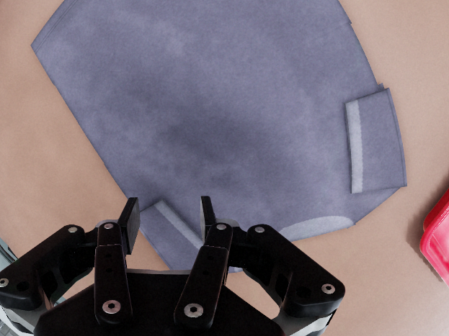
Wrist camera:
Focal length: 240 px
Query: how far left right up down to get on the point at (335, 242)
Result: 19.7 cm to the right and 9.4 cm down to line up with the point at (335, 242).
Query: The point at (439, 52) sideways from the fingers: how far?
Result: Roughly 29.6 cm to the right.
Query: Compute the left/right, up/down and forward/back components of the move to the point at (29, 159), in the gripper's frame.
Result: Using the gripper's own axes, the move from the fingertips to the point at (29, 159) is 22.9 cm to the left, 1.1 cm down and 15.9 cm forward.
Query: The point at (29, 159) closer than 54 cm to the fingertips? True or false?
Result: true
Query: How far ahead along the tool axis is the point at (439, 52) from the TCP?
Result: 1.4 cm ahead.
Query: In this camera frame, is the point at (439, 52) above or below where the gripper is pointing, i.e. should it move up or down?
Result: That's a move up.
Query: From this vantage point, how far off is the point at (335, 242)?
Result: Looks like 24.7 cm.
